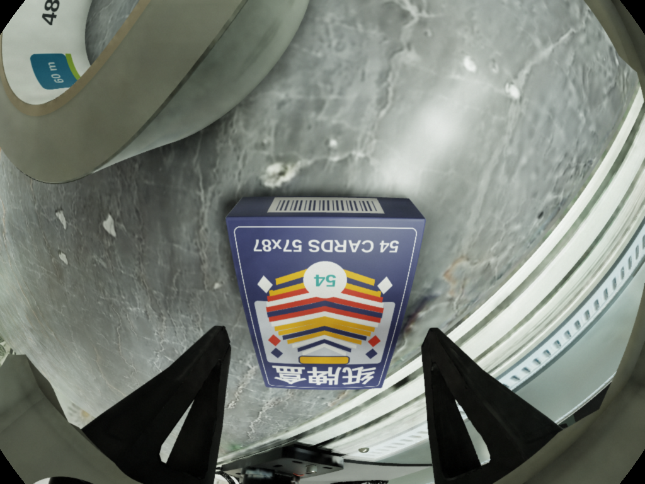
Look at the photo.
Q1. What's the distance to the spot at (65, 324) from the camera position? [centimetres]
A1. 13.7 cm

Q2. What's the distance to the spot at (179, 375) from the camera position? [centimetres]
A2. 6.5 cm

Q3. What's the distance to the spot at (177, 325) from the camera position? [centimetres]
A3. 12.3 cm

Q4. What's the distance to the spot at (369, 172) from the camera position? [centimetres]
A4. 8.5 cm

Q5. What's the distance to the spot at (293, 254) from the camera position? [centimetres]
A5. 7.8 cm

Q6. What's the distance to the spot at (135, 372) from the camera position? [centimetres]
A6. 15.8 cm

